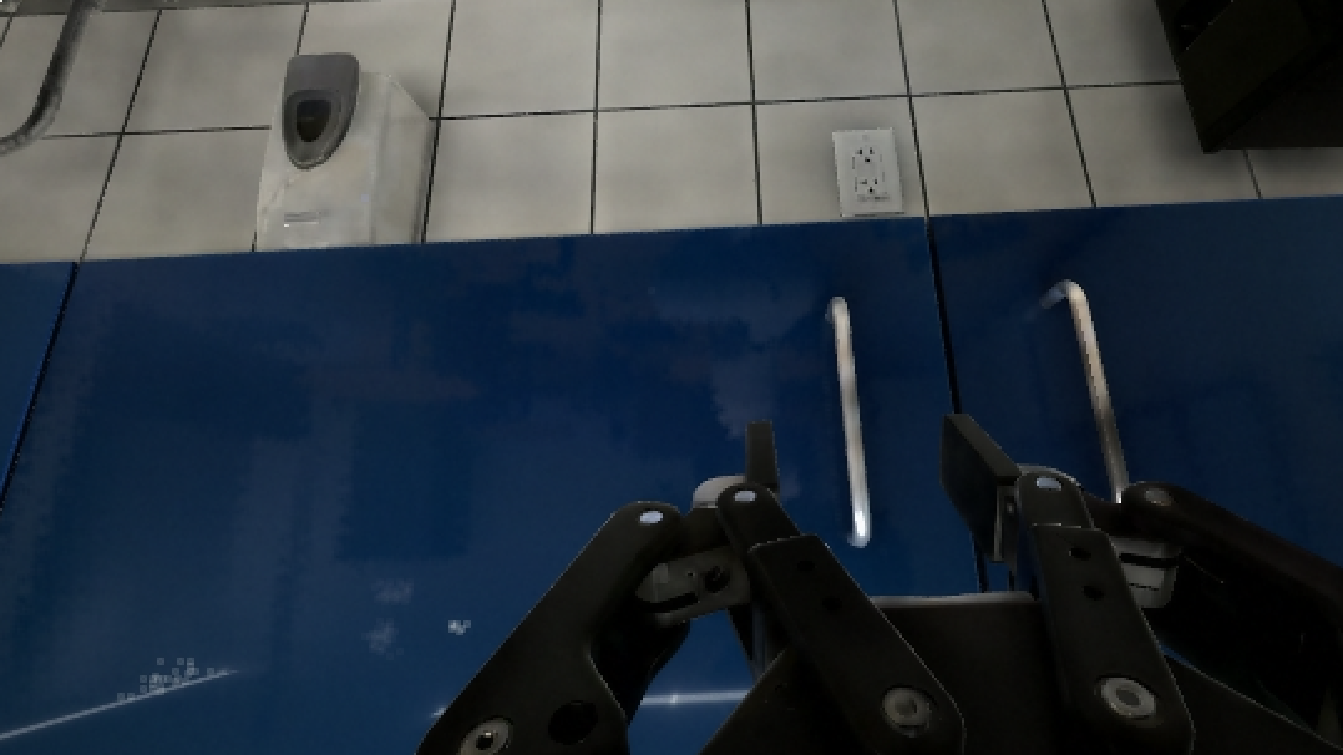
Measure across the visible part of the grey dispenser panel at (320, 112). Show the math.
True span ≈ 7.6 cm
Edge pixels: (281, 112), (355, 112)
Span in pixels = 355 - 281 = 74 px
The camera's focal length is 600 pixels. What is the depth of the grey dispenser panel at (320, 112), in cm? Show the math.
Distance from the camera = focal length · true span / span in pixels = 600 · 7.6 / 74 = 61.6 cm
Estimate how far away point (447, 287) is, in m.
0.297
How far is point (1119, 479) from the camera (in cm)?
23.8
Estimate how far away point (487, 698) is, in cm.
7.5
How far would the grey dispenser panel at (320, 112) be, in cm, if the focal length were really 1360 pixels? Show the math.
Distance from the camera = focal length · true span / span in pixels = 1360 · 7.6 / 74 = 139.7 cm
